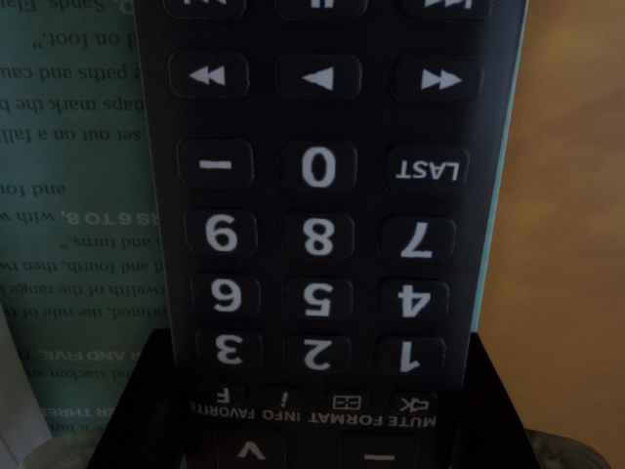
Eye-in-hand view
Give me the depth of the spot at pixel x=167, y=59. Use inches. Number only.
2.9
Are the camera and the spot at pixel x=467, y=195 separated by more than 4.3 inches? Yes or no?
No
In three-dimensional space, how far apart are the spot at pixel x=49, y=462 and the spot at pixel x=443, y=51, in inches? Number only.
3.2
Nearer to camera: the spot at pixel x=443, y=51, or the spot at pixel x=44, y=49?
spot at pixel x=443, y=51
